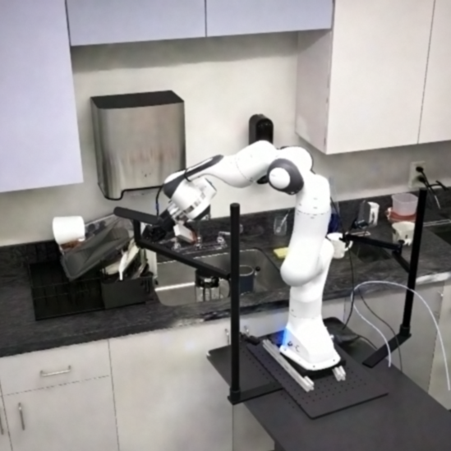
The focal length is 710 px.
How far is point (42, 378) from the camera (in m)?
2.591
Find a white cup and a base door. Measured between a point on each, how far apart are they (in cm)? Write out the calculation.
White cup: pixel (65, 232), depth ≈ 283.3 cm
Base door: pixel (52, 448), depth ≈ 274.1 cm
Difference in the image plane ≈ 83.7 cm
Depth difference = 283.3 - 274.1 = 9.2 cm
Distance = sqrt(difference in the image plane^2 + depth difference^2) = sqrt(83.7^2 + 9.2^2) = 84.2 cm
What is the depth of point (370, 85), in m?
2.797
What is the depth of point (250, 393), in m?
2.365
